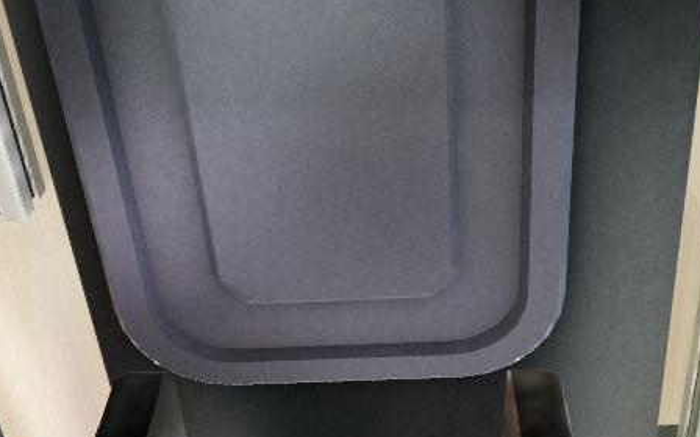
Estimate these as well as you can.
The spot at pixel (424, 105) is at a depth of 21 inches.
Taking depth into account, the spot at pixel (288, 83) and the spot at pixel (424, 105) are 3 inches apart.
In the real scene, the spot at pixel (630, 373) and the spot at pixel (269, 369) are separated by 10 inches, point to point.
